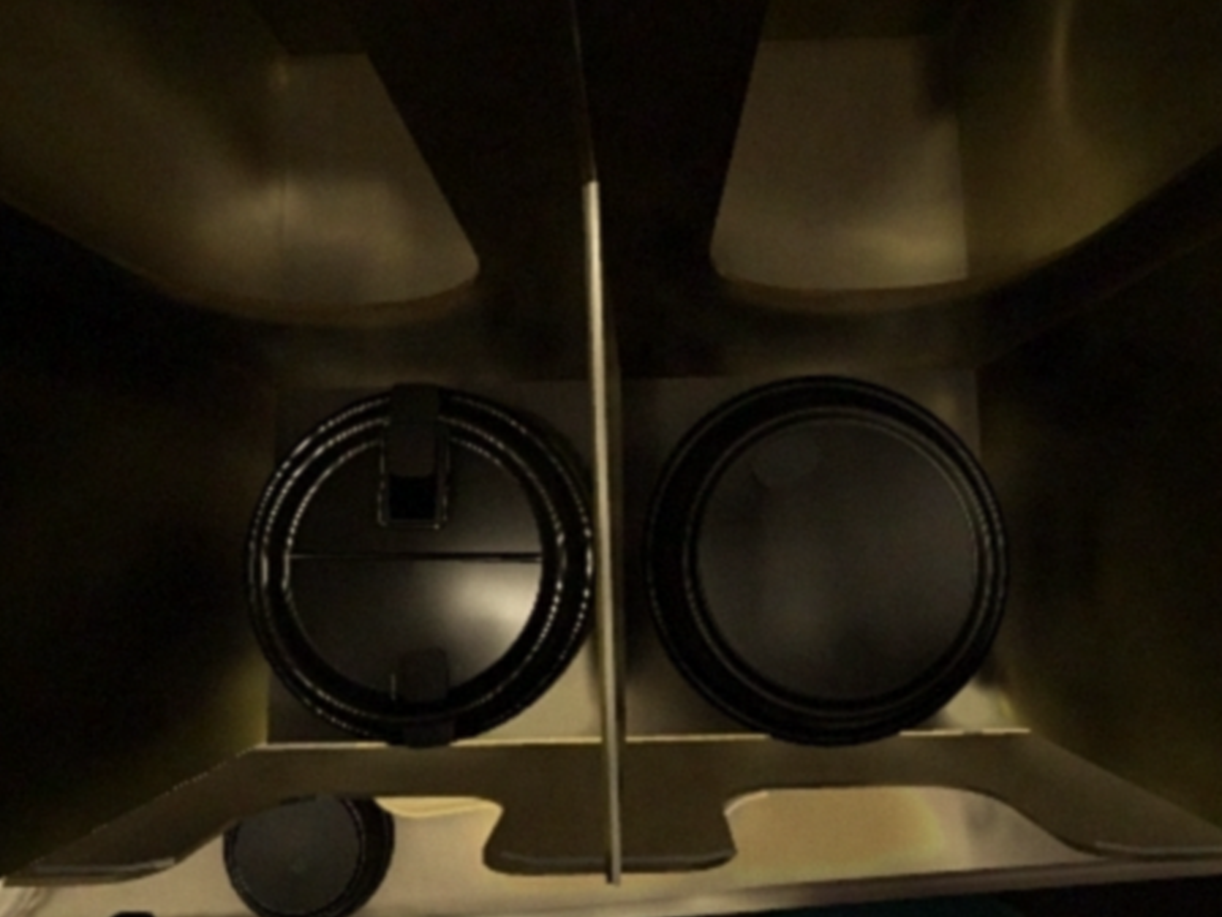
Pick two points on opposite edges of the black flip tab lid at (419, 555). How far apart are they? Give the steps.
Physical size: about 8.2 cm
Edge pixels: (419, 384), (419, 726)
Apparent size = 726 - 384 = 342 px
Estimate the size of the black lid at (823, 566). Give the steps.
Physical size: about 8.9 cm
Edge pixels: (823, 375), (823, 748)
Apparent size = 748 - 375 = 373 px
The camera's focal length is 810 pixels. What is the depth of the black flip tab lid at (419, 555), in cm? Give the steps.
Depth = focal length * physical size / apparent size = 810 * 8.2 / 342 = 19.4 cm
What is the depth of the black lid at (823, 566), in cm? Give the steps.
Depth = focal length * physical size / apparent size = 810 * 8.9 / 373 = 19.3 cm
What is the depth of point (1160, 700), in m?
0.150
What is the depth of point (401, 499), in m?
0.197
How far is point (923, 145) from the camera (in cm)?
23.8
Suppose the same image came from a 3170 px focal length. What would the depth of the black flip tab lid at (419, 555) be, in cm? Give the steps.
Depth = focal length * physical size / apparent size = 3170 * 8.2 / 342 = 76.0 cm
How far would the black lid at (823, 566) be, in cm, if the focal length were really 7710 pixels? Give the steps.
Depth = focal length * physical size / apparent size = 7710 * 8.9 / 373 = 184.0 cm
